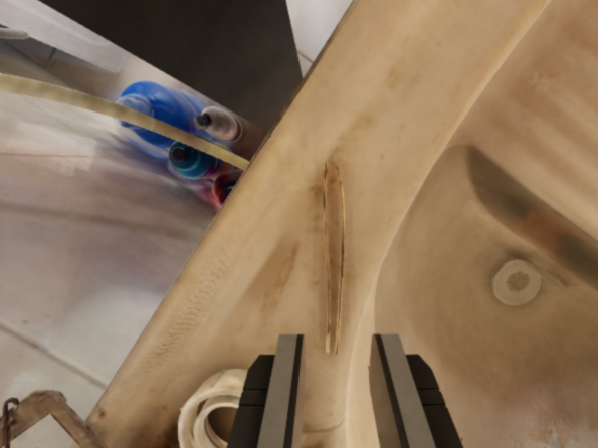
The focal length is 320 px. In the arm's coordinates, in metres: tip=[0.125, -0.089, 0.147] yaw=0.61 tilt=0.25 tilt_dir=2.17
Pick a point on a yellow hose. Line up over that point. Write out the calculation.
Yellow hose: at (15, 86)
Where the gripper would land: (331, 293)
Error right in the image ≈ -0.300 m
Error up in the image ≈ 0.131 m
Image right, in the arm's axes = (cos(yaw), sin(yaw)) = (cos(0.61), sin(0.61)) = (0.820, 0.573)
Image up, in the arm's axes = (-sin(yaw), cos(yaw)) = (-0.573, 0.820)
Move = error right · image right + error up · image up = -0.300 · (0.820, 0.573) + 0.131 · (-0.573, 0.820) = (-0.321, -0.064) m
New position = tip + move = (0.125, -0.089) + (-0.321, -0.064) = (-0.196, -0.153) m
Distance to move = √((-0.321)² + (-0.064)²) = 0.327 m
Already lined up (within 0.02 m)? 0.327 ≥ 0.02, so no
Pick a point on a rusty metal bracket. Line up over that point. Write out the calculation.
Rusty metal bracket: at (27, 413)
Where the gripper would land: (331, 293)
Error right in the image ≈ -0.134 m
Error up in the image ≈ -0.050 m
Image right, in the arm's axes = (cos(yaw), sin(yaw)) = (cos(0.61), sin(0.61)) = (0.820, 0.573)
Image up, in the arm's axes = (-sin(yaw), cos(yaw)) = (-0.573, 0.820)
Move = error right · image right + error up · image up = -0.134 · (0.820, 0.573) + (-0.050) · (-0.573, 0.820) = (-0.081, -0.118) m
New position = tip + move = (0.125, -0.089) + (-0.081, -0.118) = (0.044, -0.207) m
Distance to move = √((-0.081)² + (-0.118)²) = 0.143 m
Already lined up (within 0.02 m)? 0.143 ≥ 0.02, so no
